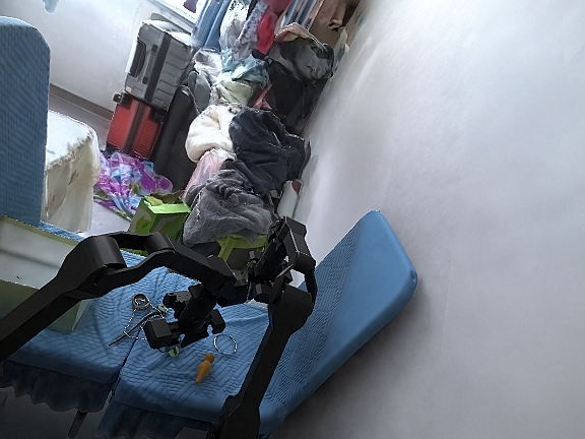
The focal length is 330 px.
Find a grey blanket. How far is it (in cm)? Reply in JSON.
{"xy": [234, 200], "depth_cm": 131.1}
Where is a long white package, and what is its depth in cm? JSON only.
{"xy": [293, 196], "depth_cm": 161.0}
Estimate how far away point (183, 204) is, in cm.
146.3
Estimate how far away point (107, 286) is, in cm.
47.9
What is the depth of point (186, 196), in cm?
154.4
